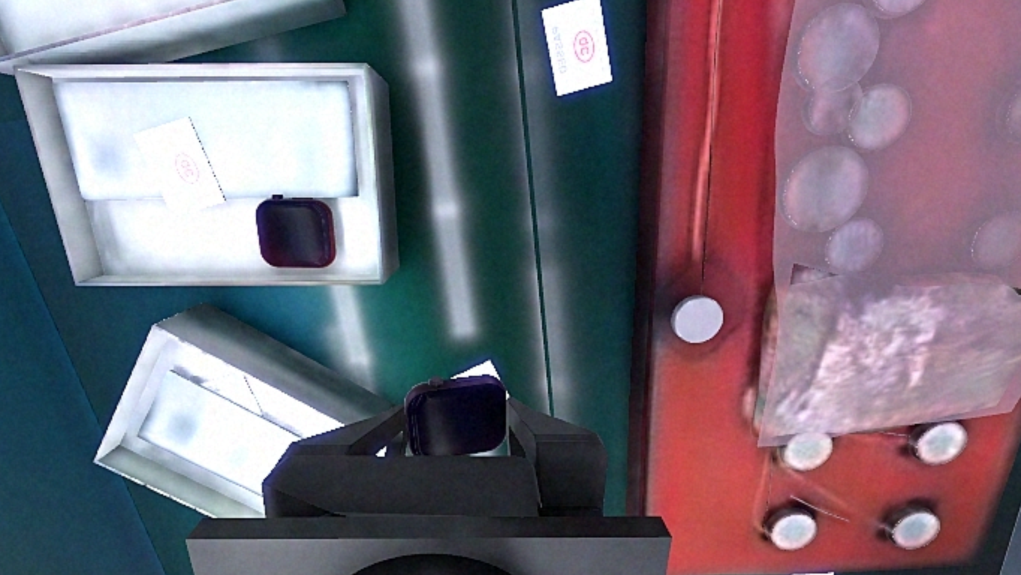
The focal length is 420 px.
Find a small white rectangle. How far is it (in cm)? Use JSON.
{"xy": [572, 50], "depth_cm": 24.8}
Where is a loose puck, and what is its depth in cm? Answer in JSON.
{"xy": [701, 319], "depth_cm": 25.9}
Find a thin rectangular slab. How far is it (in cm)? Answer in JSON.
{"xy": [313, 156], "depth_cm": 23.3}
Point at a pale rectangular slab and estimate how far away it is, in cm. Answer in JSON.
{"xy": [253, 442], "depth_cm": 28.8}
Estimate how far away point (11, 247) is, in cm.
28.5
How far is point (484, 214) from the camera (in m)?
0.278
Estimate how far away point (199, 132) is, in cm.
23.0
